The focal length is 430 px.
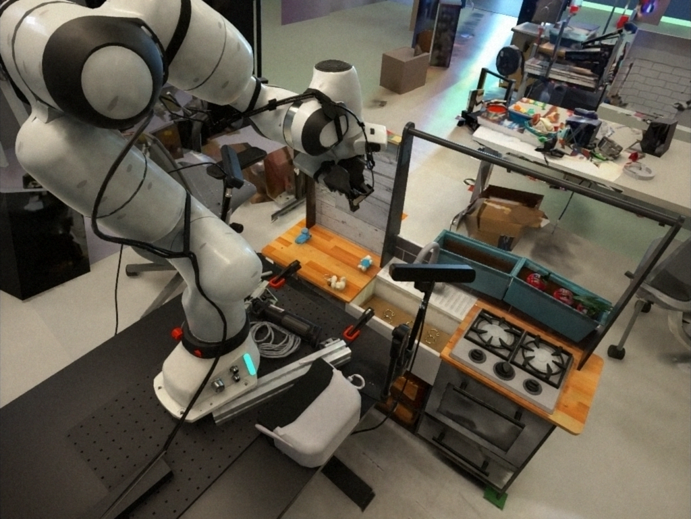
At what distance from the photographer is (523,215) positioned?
7.971ft

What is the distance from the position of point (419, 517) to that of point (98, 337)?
153.8 cm

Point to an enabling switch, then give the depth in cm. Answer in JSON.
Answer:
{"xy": [302, 328], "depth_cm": 103.4}

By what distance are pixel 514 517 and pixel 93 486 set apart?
1.321 metres

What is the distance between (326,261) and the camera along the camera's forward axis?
1510 mm

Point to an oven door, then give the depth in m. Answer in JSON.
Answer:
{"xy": [480, 423], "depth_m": 1.327}

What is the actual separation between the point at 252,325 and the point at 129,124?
72.3 centimetres

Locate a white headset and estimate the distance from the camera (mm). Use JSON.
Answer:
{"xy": [333, 403], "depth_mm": 868}

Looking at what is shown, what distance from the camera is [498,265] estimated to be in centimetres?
134.1

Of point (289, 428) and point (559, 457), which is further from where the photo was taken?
point (559, 457)

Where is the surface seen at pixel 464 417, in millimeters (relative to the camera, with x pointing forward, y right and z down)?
(1357, 379, 504)

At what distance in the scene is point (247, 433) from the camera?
0.887 meters

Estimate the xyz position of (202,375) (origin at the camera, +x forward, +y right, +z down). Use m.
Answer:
(0.826, -0.278, 0.224)

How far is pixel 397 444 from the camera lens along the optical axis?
162.8cm

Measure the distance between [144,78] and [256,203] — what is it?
235.3 centimetres

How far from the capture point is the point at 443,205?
2.833m

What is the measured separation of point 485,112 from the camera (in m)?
2.389

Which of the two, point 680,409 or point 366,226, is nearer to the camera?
point 366,226

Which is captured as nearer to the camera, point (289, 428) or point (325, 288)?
point (289, 428)

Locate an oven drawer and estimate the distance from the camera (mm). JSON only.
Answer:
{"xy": [457, 451], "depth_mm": 1492}

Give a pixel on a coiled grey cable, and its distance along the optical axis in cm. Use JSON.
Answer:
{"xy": [280, 354], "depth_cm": 100.9}

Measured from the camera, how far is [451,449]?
144.1 centimetres
